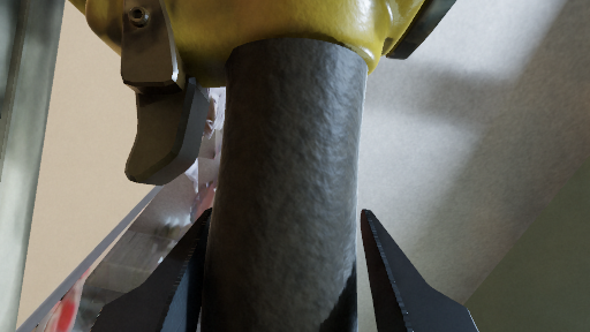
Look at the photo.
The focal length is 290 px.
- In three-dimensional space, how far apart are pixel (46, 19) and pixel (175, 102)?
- 5 centimeters.
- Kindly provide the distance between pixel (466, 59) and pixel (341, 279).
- 179 centimeters.
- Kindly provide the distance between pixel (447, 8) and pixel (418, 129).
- 181 centimeters.
